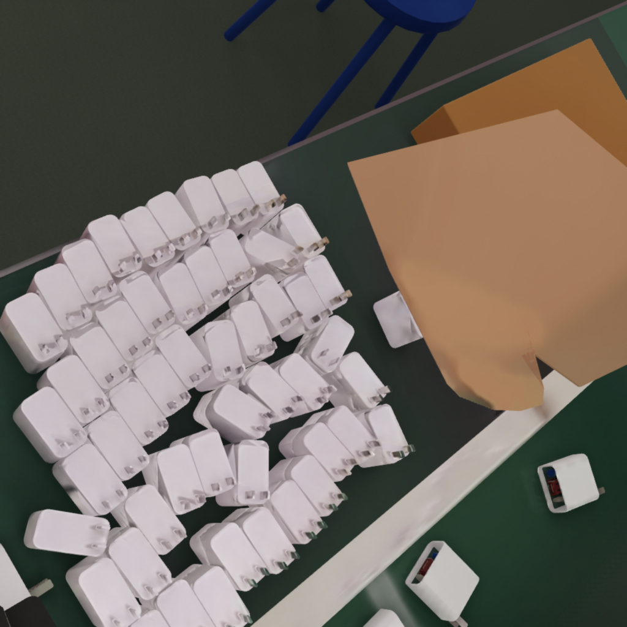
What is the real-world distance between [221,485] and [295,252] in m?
0.21

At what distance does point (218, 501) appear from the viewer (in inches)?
24.93

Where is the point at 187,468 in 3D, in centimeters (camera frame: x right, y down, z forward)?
(-9.7, 12.0, 58.3)

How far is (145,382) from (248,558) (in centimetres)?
15.9

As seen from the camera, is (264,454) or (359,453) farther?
(359,453)

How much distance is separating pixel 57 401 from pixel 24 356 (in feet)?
0.17

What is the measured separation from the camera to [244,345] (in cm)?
63.2

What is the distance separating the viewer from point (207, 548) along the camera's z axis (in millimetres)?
585

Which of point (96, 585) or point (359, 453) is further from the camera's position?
point (359, 453)

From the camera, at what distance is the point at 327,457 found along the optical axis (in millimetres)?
641

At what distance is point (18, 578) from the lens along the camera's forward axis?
53.2cm

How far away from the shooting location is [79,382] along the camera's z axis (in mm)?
562

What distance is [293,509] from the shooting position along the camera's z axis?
2.017 ft

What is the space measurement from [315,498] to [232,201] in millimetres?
265

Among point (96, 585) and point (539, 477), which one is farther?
point (539, 477)

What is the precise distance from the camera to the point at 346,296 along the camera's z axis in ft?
2.23

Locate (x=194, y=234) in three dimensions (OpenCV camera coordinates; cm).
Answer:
(-10.0, -6.6, 63.1)
